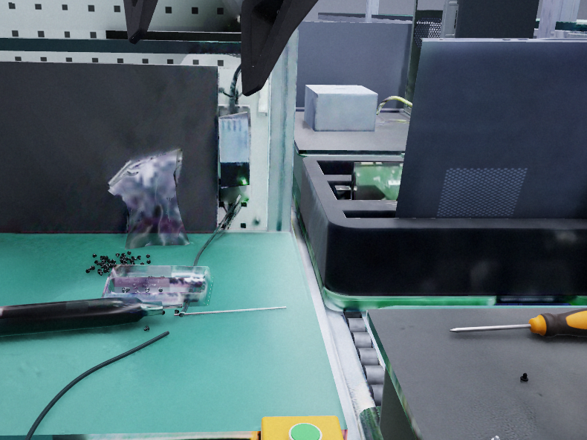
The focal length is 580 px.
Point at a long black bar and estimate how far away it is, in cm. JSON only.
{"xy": [226, 38], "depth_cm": 85.3}
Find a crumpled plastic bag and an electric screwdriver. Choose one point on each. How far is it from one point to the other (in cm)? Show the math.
Crumpled plastic bag: at (160, 210), depth ~ 91.8 cm
Electric screwdriver: at (69, 320), depth ~ 65.4 cm
Offset across the image ~ 13.7 cm
Depth offset = 91.8 - 65.4 = 26.4 cm
Total distance = sqrt(offset across the image**2 + depth offset**2) = sqrt(13.7**2 + 26.4**2) = 29.7 cm
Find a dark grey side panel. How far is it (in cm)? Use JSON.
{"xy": [466, 120], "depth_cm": 72.4}
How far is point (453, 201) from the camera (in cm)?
79.3
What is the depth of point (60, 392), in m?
0.556
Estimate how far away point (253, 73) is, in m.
0.299
